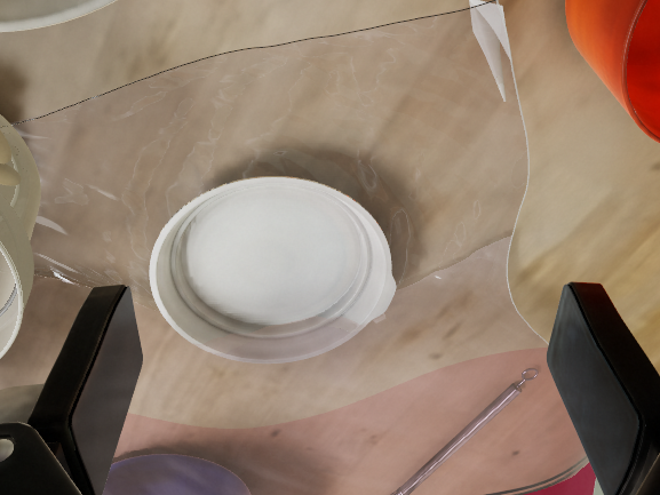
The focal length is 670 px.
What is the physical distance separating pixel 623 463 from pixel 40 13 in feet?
0.521

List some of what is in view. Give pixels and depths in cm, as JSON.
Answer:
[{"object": "white lid", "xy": [275, 261], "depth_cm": 27.6}]

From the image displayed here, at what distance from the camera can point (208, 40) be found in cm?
22.2

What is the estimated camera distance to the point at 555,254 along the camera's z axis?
29.7cm

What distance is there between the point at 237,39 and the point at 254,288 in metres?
0.106

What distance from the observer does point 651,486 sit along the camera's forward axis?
0.088 meters

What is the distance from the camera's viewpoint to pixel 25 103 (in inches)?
9.00

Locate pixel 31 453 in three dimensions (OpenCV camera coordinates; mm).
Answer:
(-41, 28, 90)

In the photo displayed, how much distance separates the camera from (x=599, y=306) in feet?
0.406

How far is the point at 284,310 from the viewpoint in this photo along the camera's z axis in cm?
29.3

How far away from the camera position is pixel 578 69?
0.798 feet

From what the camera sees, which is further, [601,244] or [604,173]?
[601,244]

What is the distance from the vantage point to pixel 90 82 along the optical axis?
0.744 feet

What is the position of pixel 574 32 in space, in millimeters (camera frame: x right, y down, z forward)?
(79, -70, 218)

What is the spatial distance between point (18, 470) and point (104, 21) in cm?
16.6

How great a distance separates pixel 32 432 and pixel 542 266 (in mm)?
249

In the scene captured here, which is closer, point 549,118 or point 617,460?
point 617,460

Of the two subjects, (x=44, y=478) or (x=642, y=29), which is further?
(x=642, y=29)
